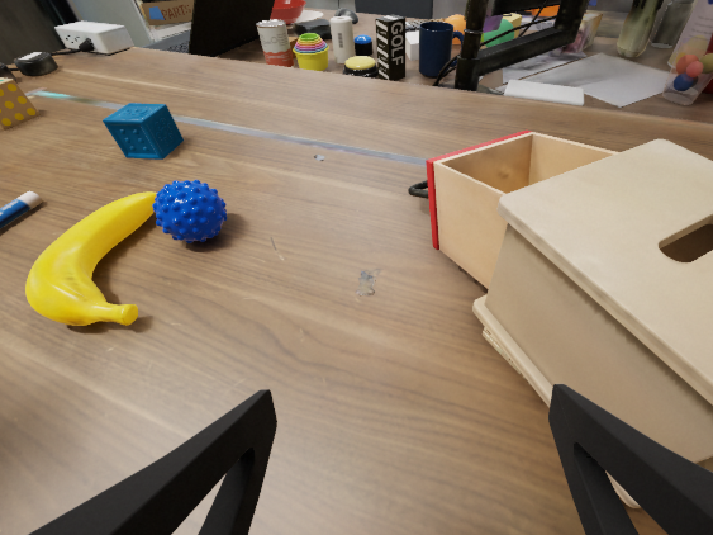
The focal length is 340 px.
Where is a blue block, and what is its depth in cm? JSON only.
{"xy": [133, 136], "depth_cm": 44.1}
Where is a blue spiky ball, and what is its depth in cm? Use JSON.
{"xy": [189, 206], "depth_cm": 31.2}
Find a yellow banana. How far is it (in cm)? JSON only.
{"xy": [66, 296], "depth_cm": 26.1}
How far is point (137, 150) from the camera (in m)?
0.456
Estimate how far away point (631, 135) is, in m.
0.501
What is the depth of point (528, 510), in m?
0.194
